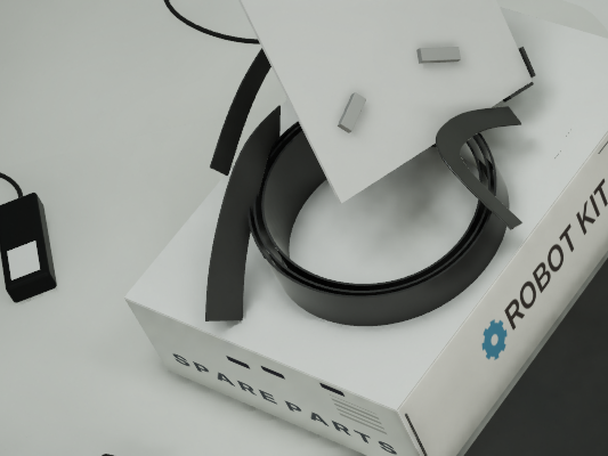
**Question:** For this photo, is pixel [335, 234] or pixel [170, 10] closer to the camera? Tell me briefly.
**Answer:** Pixel [335, 234] is in front.

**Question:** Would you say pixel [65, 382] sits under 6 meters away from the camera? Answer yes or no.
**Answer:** yes

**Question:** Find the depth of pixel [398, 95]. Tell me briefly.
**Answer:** 2.38 meters from the camera.

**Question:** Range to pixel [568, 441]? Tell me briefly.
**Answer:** About 2.32 meters from the camera.

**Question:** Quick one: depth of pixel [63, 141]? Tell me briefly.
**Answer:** It's about 2.80 meters away.

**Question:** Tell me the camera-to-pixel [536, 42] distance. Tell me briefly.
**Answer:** Maybe 2.51 meters.

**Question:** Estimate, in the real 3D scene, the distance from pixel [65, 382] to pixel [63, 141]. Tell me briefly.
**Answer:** My estimate is 0.32 meters.

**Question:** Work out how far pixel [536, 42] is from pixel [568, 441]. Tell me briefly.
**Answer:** ~0.40 meters

